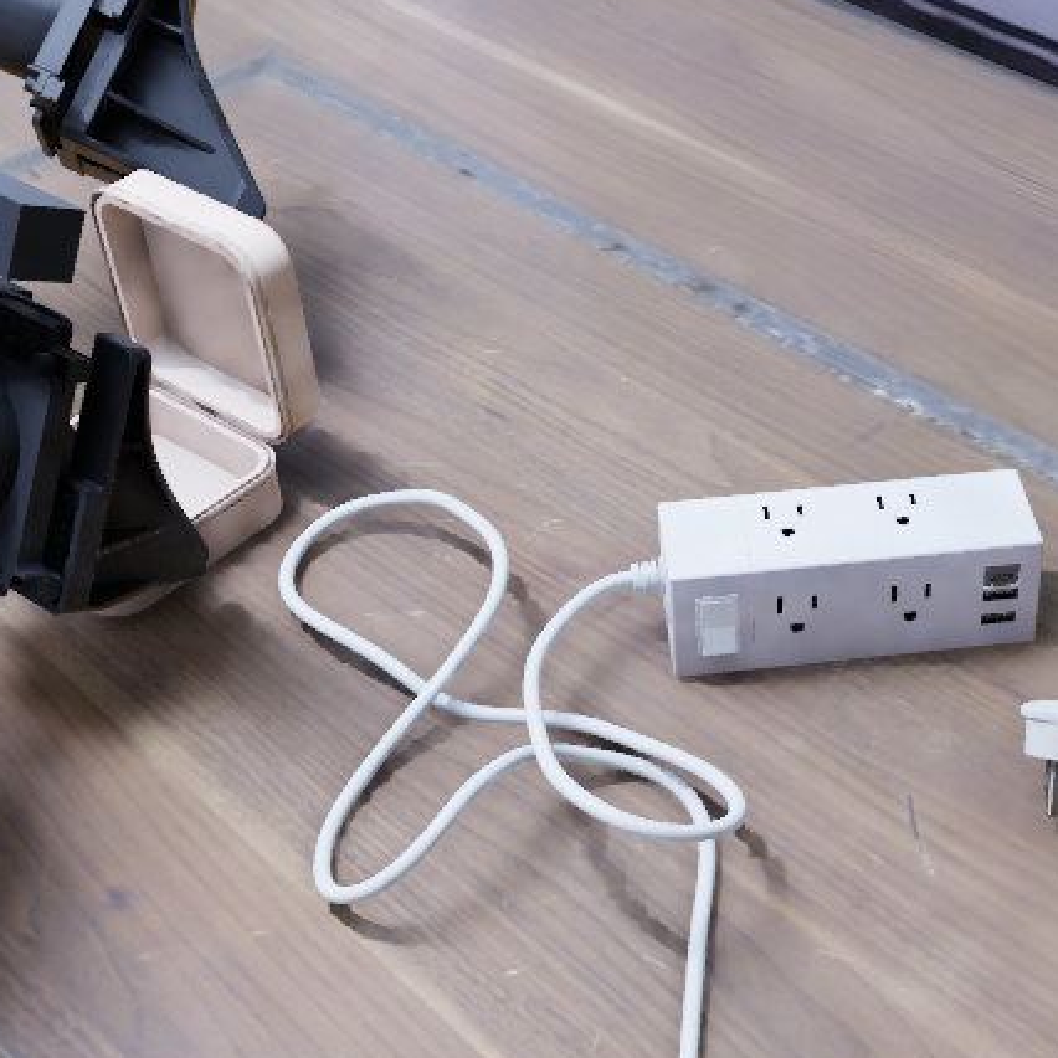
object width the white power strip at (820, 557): 2.6 inches
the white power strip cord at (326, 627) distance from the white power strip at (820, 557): 7.6 inches
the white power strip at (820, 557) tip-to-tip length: 6.1 inches
